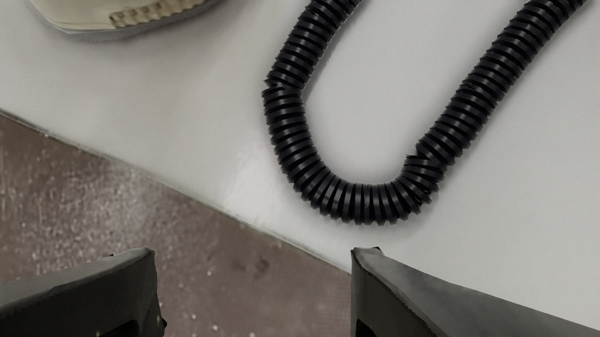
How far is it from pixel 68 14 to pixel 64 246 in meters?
0.089

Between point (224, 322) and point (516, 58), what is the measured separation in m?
0.143

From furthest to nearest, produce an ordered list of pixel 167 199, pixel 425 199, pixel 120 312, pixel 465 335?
pixel 167 199
pixel 425 199
pixel 120 312
pixel 465 335

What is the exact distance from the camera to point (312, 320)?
195 millimetres

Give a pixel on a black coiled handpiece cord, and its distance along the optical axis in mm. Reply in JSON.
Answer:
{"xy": [433, 147], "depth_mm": 184}

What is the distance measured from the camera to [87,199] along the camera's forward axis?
0.687 ft

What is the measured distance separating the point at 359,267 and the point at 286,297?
12.5cm

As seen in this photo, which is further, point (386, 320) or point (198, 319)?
point (198, 319)

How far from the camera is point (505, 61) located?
0.604ft

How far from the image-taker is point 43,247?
210 mm

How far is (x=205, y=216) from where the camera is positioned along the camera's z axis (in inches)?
8.00

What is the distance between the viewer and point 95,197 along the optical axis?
209 millimetres

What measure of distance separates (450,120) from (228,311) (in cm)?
10.8

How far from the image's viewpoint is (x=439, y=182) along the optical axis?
0.616ft

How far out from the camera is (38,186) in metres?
0.212

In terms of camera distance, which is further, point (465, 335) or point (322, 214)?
point (322, 214)

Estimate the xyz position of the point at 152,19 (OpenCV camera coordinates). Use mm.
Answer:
(-58, -58, 206)

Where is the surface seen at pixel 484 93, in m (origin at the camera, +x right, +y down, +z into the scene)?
(0.064, -0.026, 0.184)
